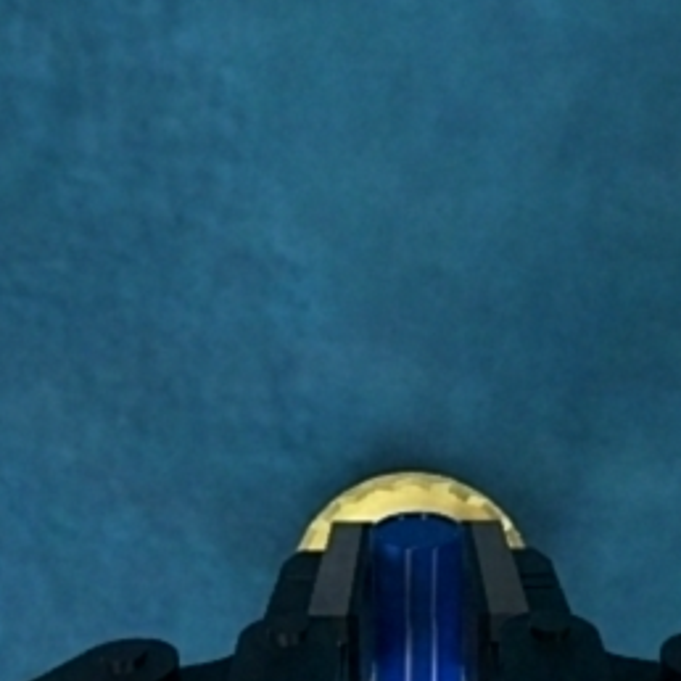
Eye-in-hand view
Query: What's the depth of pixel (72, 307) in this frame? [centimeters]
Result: That's 19.1 cm.
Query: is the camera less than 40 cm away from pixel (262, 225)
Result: Yes
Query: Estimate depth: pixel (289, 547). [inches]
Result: Depth: 7.7 in.
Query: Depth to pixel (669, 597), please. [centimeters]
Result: Close to 19.2 cm.
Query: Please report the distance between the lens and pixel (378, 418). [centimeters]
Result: Around 19.0 cm.
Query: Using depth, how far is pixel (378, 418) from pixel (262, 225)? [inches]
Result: Estimated: 1.7 in.
